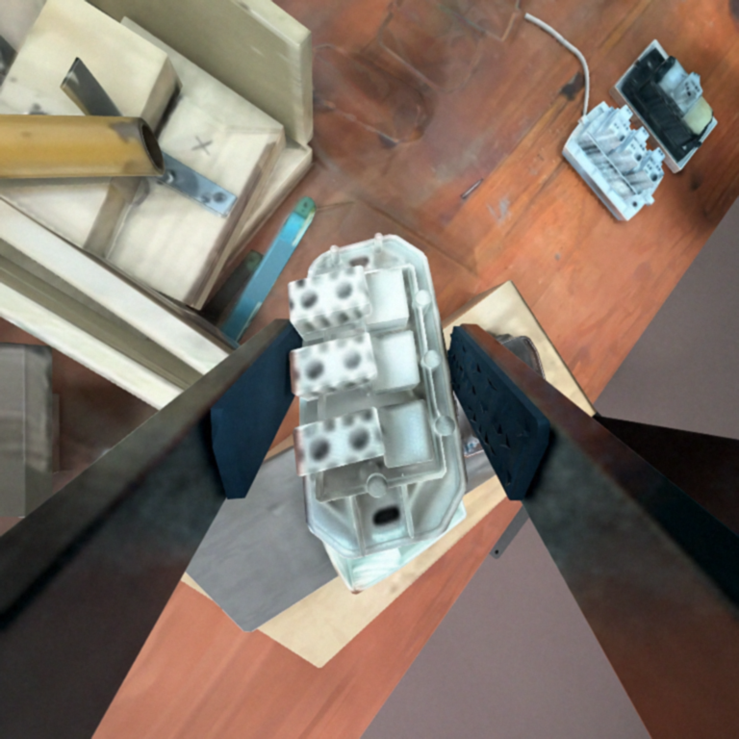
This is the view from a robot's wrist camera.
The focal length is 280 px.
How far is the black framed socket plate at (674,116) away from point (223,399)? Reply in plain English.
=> It comes to 20.3 inches.
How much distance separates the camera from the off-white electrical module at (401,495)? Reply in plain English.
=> It's 3.3 inches away.
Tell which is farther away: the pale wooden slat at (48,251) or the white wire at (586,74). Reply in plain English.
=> The white wire.
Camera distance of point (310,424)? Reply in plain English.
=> It's 2.7 inches away.
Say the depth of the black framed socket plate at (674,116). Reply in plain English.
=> Around 11.8 inches.
